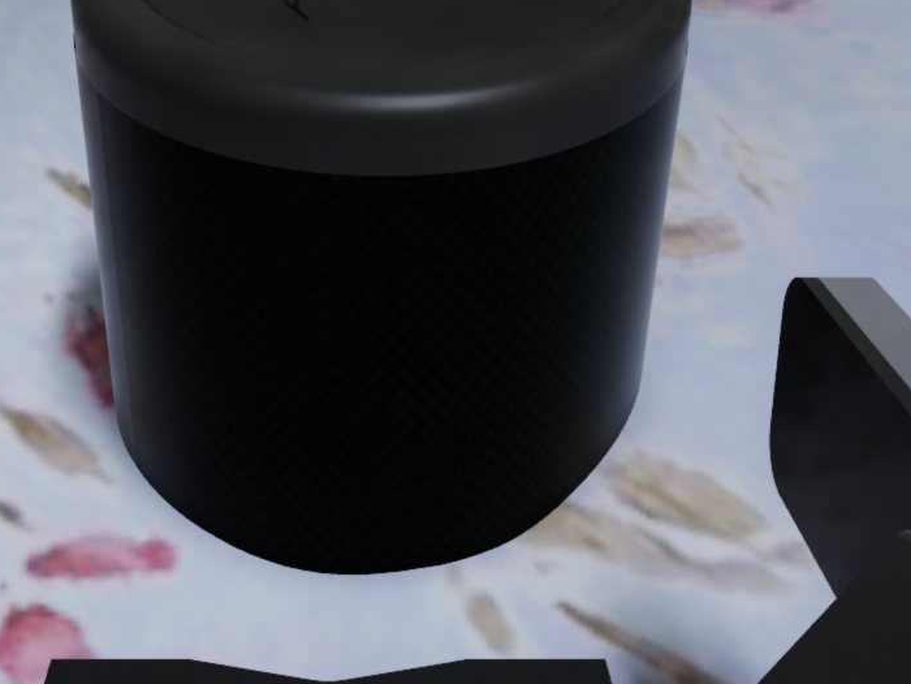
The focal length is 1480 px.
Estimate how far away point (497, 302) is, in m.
0.17
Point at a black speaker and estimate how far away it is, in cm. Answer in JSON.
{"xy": [413, 257], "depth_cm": 16.7}
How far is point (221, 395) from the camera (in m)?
0.19
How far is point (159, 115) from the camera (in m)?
0.17
